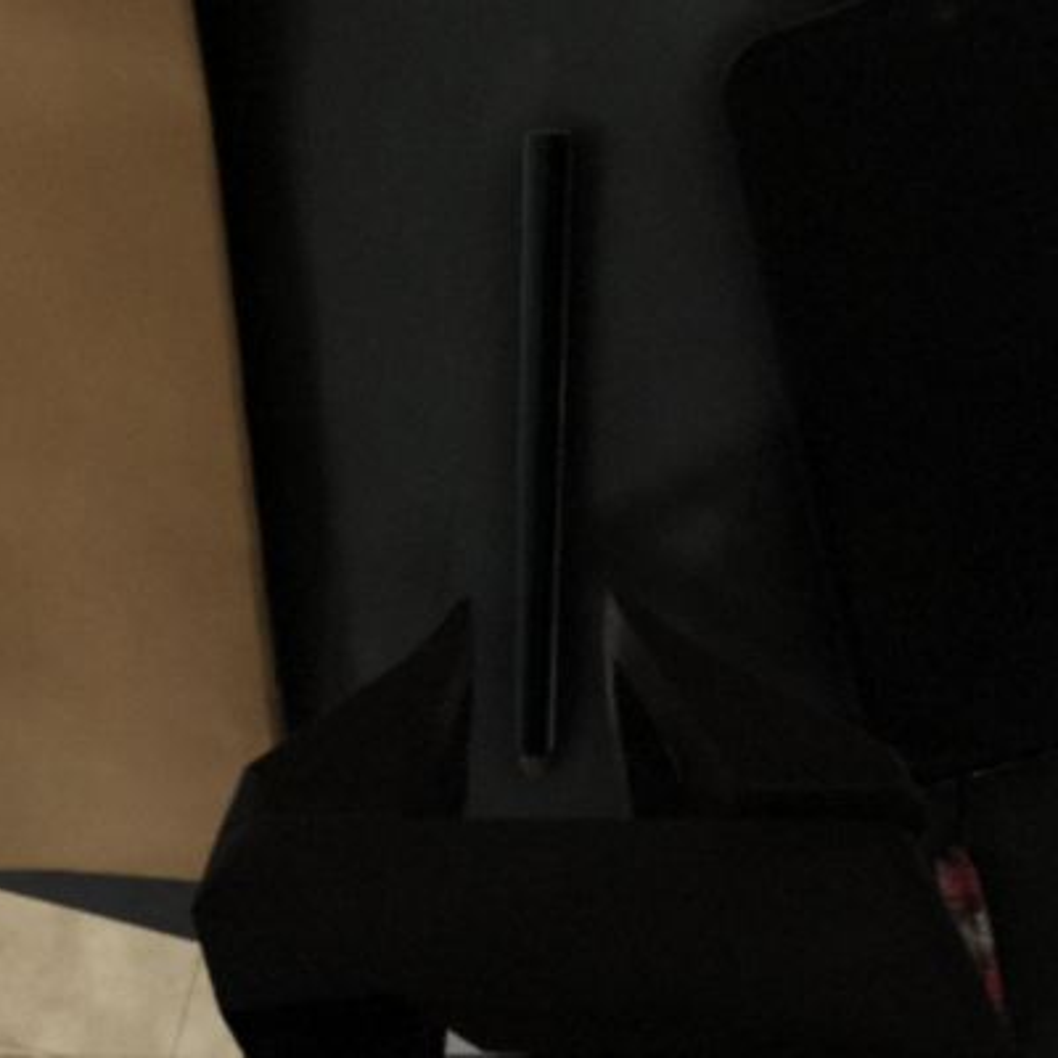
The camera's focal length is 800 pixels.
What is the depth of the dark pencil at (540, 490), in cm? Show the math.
Real size ≈ 14.0 cm
Opposite edges: (535, 777), (548, 129)
Apparent size = sqrt((548 - 535)^2 + (777 - 129)^2) = 648 px
Distance = focal length * real size / apparent size = 800 * 14.0 / 648 = 17.3 cm
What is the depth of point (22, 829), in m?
0.190
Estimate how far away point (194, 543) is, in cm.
17.0
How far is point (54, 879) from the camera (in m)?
0.208
